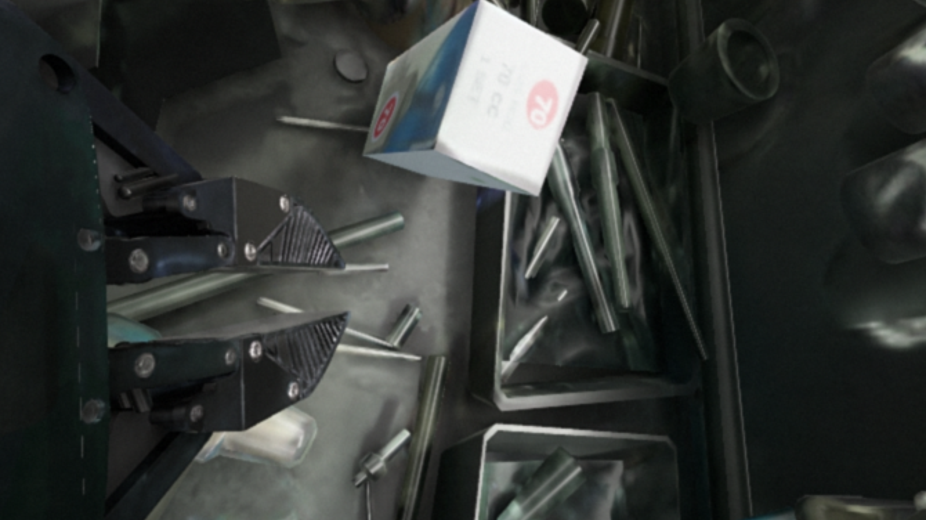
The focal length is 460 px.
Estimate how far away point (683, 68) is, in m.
0.318
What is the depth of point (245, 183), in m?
0.125
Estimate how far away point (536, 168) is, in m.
0.171
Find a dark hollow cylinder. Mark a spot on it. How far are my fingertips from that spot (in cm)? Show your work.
Where the fingertips would meet: pixel (315, 291), depth ≈ 19.1 cm
Dark hollow cylinder: pixel (711, 76), depth ≈ 29.6 cm
Forward = object depth - fingertip depth = 29.6 - 19.1 = 10.5 cm
Right of the fingertips ≈ 21.2 cm
Down from the fingertips ≈ -12.9 cm
Distance = √(forward² + right² + down²) = √(10.5² + 21.2² + (-12.9)²) = 26.9 cm
